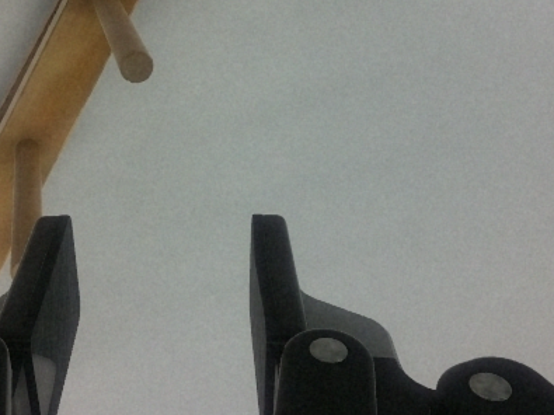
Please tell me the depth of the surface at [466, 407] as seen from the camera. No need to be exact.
9 centimeters.
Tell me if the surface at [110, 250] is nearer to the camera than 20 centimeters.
No.
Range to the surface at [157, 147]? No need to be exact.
31 centimeters.
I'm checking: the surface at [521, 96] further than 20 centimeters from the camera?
Yes.
